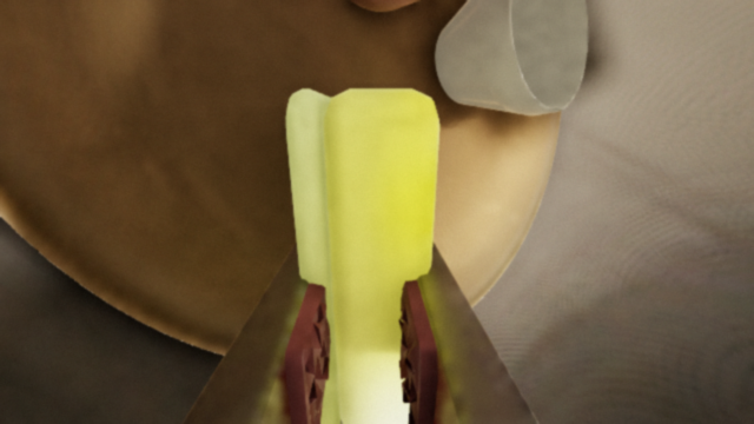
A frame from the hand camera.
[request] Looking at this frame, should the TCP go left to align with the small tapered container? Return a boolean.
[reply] false
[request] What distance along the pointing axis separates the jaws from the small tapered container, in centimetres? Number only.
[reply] 6.9
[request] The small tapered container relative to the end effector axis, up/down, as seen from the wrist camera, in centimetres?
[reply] up by 5.4
